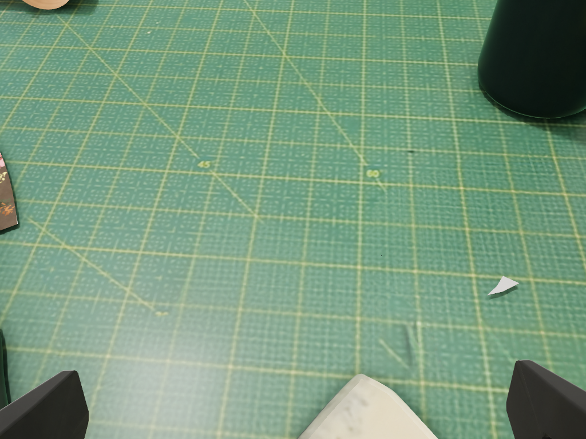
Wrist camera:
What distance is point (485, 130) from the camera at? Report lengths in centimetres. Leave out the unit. 27.9
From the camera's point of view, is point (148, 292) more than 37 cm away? No.
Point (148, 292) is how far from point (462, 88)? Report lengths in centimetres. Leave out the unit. 21.3
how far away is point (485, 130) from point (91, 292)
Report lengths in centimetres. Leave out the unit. 22.0
